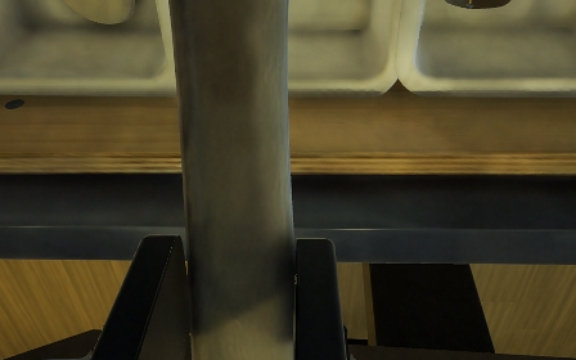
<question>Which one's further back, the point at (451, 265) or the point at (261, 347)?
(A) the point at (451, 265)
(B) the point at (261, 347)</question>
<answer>A</answer>
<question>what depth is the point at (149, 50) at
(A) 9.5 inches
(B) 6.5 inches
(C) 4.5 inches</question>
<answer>A</answer>
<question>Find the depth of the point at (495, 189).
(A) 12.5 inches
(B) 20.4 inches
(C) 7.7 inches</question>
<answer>C</answer>
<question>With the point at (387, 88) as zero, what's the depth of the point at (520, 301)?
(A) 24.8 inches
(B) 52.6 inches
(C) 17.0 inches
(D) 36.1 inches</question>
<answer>B</answer>
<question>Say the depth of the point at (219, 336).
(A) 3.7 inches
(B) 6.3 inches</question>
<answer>A</answer>
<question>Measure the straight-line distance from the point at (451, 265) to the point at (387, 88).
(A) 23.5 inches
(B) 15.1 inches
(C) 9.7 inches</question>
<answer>C</answer>
